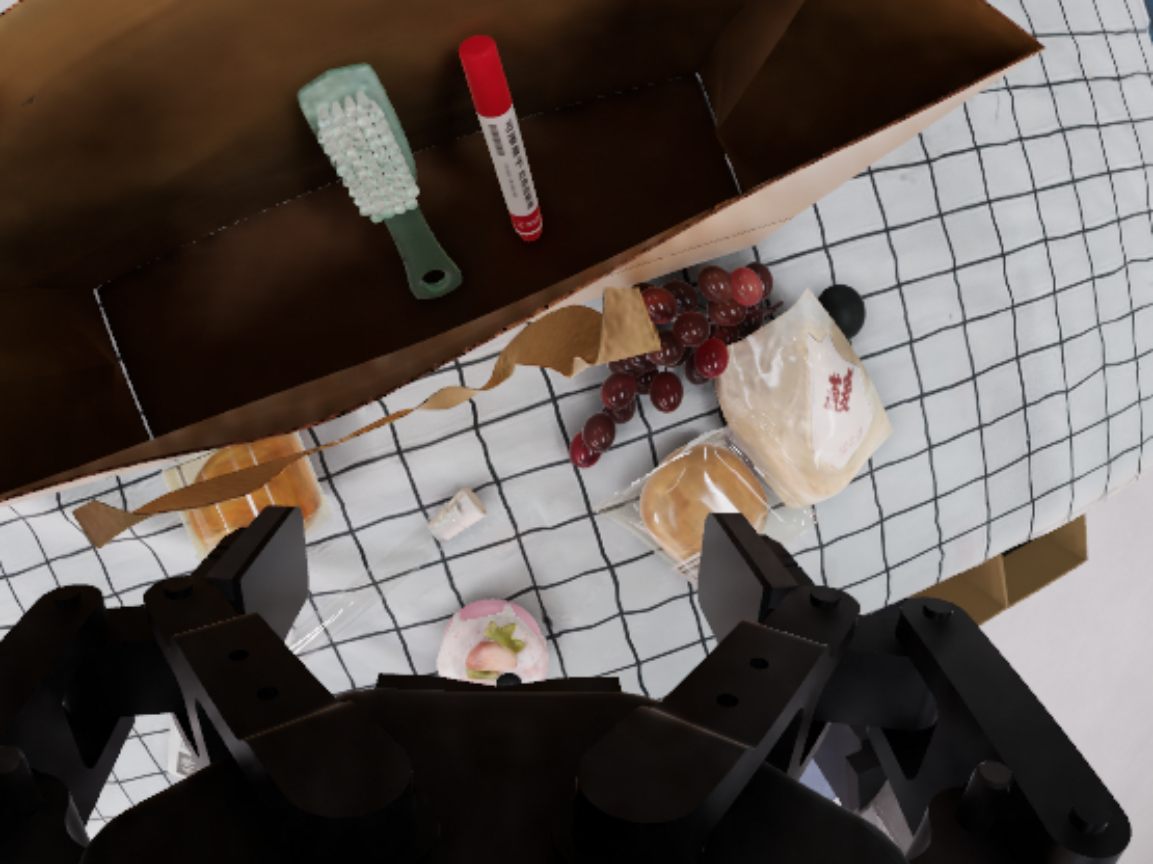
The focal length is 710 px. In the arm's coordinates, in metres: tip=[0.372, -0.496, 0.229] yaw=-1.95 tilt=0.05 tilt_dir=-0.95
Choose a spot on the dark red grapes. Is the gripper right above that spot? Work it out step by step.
Dark red grapes: pixel (636, 379)
Spot straight below the gripper: (495, 372)
Error right in the image ≈ 0.079 m
Error up in the image ≈ 0.000 m
Image right, in the arm's axes = (cos(yaw), sin(yaw)) = (cos(-1.95), sin(-1.95)) = (-0.370, -0.929)
Image up, in the arm's axes = (-sin(yaw), cos(yaw)) = (0.929, -0.370)
Move = error right × image right + error up × image up = 0.079 × (-0.370, -0.929) + 0.000 × (0.929, -0.370) = (-0.029, -0.073) m
Target = tip + move = (0.372, -0.496) + (-0.029, -0.073) = (0.343, -0.569) m
Length of the move = √((-0.029)² + (-0.073)²) = 0.079 m
Lined up (within 0.02 m)? 0.079 ≥ 0.02, so no
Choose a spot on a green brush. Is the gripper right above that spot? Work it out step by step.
Green brush: pixel (362, 113)
Spot straight below the gripper: (495, 372)
Error right in the image ≈ -0.054 m
Error up in the image ≈ 0.120 m
Image right, in the arm's axes = (cos(yaw), sin(yaw)) = (cos(-1.95), sin(-1.95)) = (-0.370, -0.929)
Image up, in the arm's axes = (-sin(yaw), cos(yaw)) = (0.929, -0.370)
Move = error right × image right + error up × image up = -0.054 × (-0.370, -0.929) + 0.120 × (0.929, -0.370) = (0.131, 0.006) m
Target = tip + move = (0.372, -0.496) + (0.131, 0.006) = (0.503, -0.490) m
Length of the move = √(0.131² + 0.006²) = 0.131 m
Lined up (within 0.02 m)? 0.131 ≥ 0.02, so no
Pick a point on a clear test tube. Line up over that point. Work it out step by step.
Clear test tube: pixel (316, 624)
Spot straight below the gripper: (495, 372)
Error right in the image ≈ -0.113 m
Error up in the image ≈ -0.155 m
Image right, in the arm's axes = (cos(yaw), sin(yaw)) = (cos(-1.95), sin(-1.95)) = (-0.370, -0.929)
Image up, in the arm's axes = (-sin(yaw), cos(yaw)) = (0.929, -0.370)
Move = error right × image right + error up × image up = -0.113 × (-0.370, -0.929) + (-0.155) × (0.929, -0.370) = (-0.102, 0.162) m
Target = tip + move = (0.372, -0.496) + (-0.102, 0.162) = (0.270, -0.334) m
Length of the move = √((-0.102)² + 0.162²) = 0.191 m
Lined up already (within 0.02 m)? 0.191 ≥ 0.02, so no
